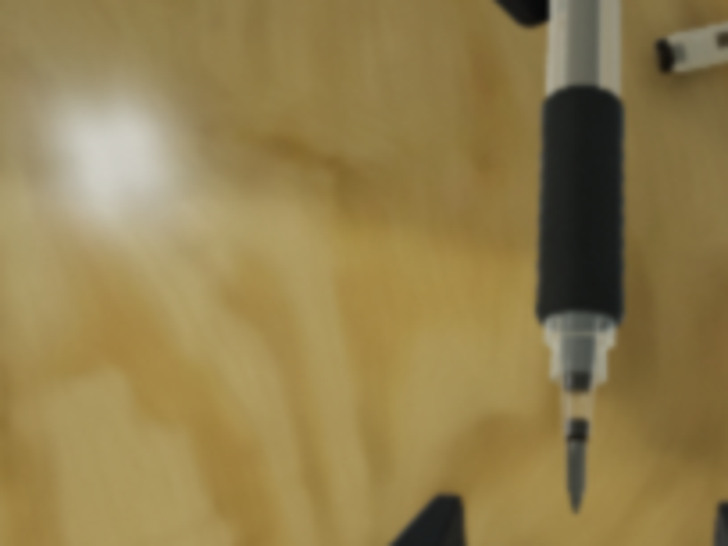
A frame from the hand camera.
Give the depth of the ink refill at pixel 583,383 relative to the camera.
A. 11 centimeters
B. 6 centimeters
C. 31 centimeters
D. 18 centimeters

A.

camera to the clear pen at pixel 711,41 distance pls
A. 11 centimeters
B. 23 centimeters

B.

Does the camera see the spot at pixel 347,87 at a greater distance than the spot at pixel 576,144?
A. Yes
B. No

A.

Guess how far the spot at pixel 426,333 is from the lens.
A. 16 centimeters
B. 23 centimeters

B.

Estimate how far from the lens the spot at pixel 326,237 is.
A. 51 centimeters
B. 24 centimeters

B.

